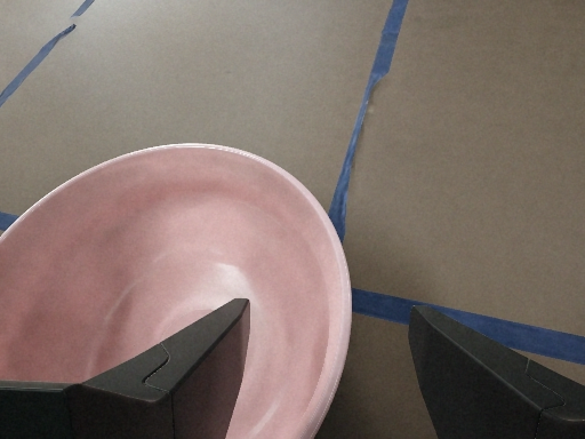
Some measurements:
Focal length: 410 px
Seen from the camera, the spot at pixel column 494, row 105 lies at a depth of 21.2 cm.
The estimated depth of the spot at pixel column 270, row 95 from the camera is 24.1 cm.
Relative to the camera, the spot at pixel column 266, row 406 sits at a depth of 14.0 cm.
